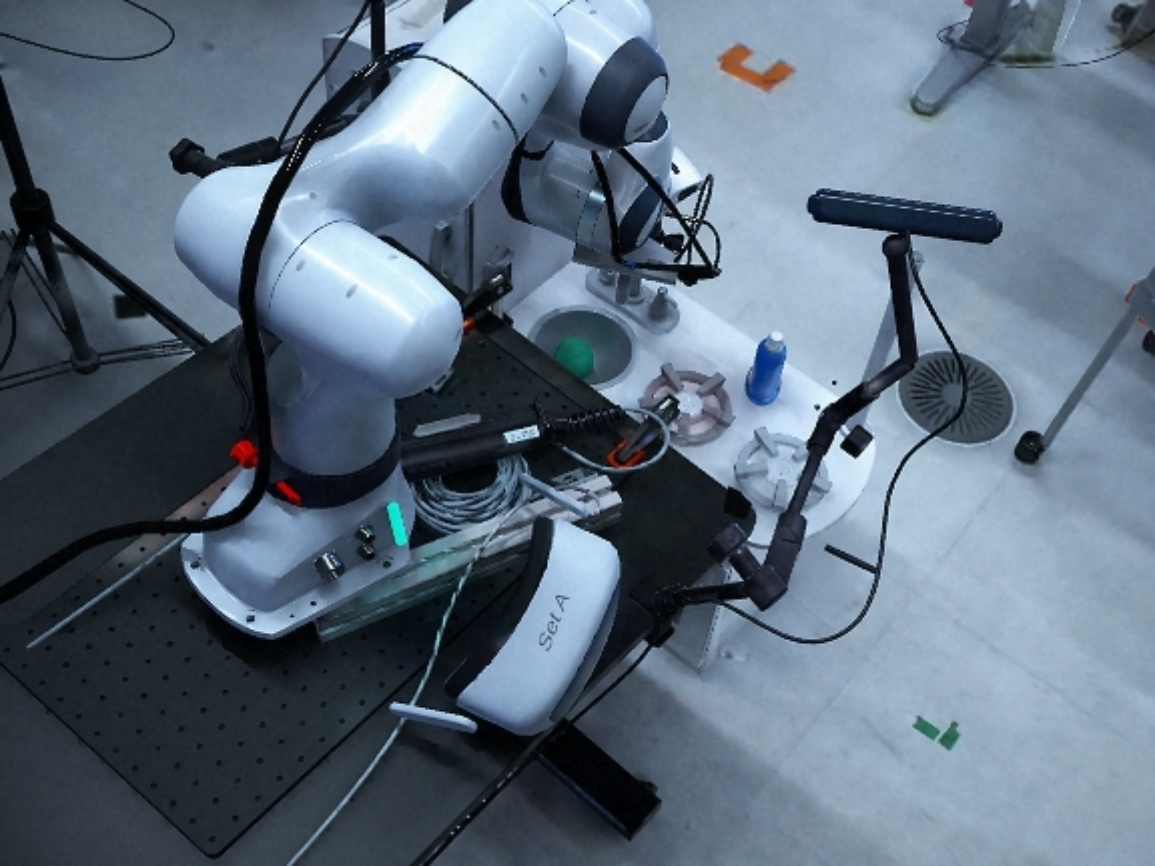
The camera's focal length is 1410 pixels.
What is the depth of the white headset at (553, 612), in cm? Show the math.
True span ≈ 19.6 cm
Edge pixels: (493, 723), (596, 535)
Span in pixels = √((596 − 493)² + (723 − 535)²) = 214 px
Distance = focal length × true span ÷ span in pixels = 1410 × 19.6 ÷ 214 = 129.1 cm
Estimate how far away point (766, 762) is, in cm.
218.8
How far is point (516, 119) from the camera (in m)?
1.166
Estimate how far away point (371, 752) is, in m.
1.321
